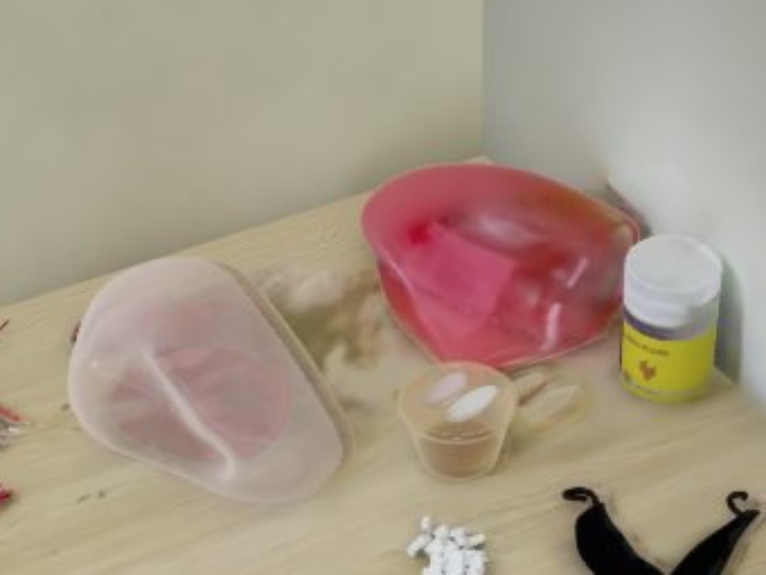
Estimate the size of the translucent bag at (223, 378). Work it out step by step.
Real span ≈ 19.4 cm
Endpoints: (83, 319), (353, 434)
Span in the image = √((353 - 83)² + (434 - 319)²) = 293 px
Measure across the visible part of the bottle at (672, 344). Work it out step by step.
Real span ≈ 6.6 cm
Endpoints: (622, 339), (713, 348)
Span in the image = √((713 - 622)² + (348 - 339)²) = 91 px
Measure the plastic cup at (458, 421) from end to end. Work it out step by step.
Real span ≈ 8.3 cm
Endpoints: (458, 361), (458, 479)
Span in the image = 479 - 361 = 118 px
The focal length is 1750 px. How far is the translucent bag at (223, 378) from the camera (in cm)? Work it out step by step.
Distance = focal length · real span / span in the image = 1750 · 19.4 / 293 = 115.9 cm
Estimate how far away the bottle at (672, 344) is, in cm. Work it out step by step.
Distance = focal length · real span / span in the image = 1750 · 6.6 / 91 = 126.9 cm
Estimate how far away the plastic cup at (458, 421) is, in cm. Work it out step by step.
Distance = focal length · real span / span in the image = 1750 · 8.3 / 118 = 123.1 cm
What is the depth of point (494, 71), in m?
1.456
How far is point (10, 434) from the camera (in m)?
1.215
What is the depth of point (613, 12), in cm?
126.8
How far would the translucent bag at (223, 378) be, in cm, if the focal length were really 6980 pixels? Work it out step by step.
Distance = focal length · real span / span in the image = 6980 · 19.4 / 293 = 462.2 cm
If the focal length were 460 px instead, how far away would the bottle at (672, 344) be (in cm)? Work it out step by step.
Distance = focal length · real span / span in the image = 460 · 6.6 / 91 = 33.4 cm
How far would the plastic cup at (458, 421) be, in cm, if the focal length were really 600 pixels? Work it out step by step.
Distance = focal length · real span / span in the image = 600 · 8.3 / 118 = 42.2 cm
